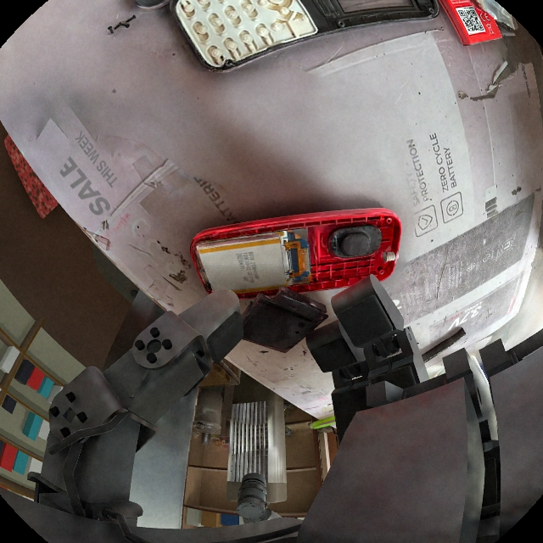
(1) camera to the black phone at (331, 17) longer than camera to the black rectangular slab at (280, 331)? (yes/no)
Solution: No.
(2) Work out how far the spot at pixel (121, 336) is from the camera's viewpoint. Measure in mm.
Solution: 384 millimetres.
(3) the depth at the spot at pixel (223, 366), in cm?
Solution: 102.5 centimetres.
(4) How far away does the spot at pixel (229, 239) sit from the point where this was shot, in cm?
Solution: 12.0 centimetres.
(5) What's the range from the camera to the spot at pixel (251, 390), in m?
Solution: 1.496 metres.
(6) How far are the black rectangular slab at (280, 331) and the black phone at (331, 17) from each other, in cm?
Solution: 15.7 centimetres.
